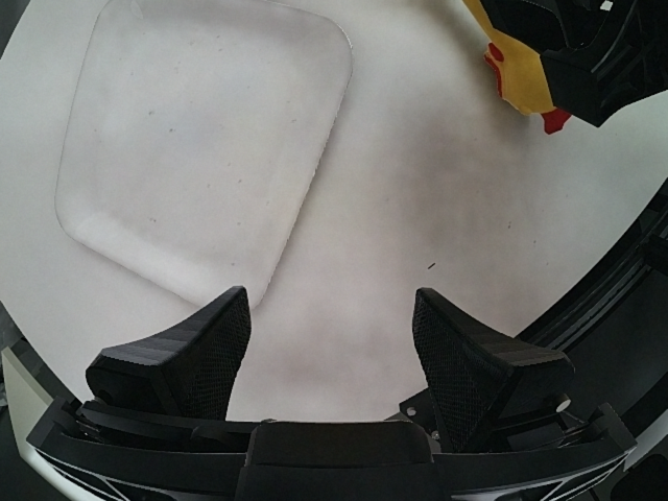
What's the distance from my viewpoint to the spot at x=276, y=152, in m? It's about 0.198 m away.
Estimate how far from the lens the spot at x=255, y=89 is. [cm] Roughly 18.4 cm.
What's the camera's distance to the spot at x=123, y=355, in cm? Estimated at 5.5 cm.
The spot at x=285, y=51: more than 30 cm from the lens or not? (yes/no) No
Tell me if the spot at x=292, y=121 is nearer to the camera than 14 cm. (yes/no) No
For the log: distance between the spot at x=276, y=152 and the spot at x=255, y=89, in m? Best guess: 0.049 m.
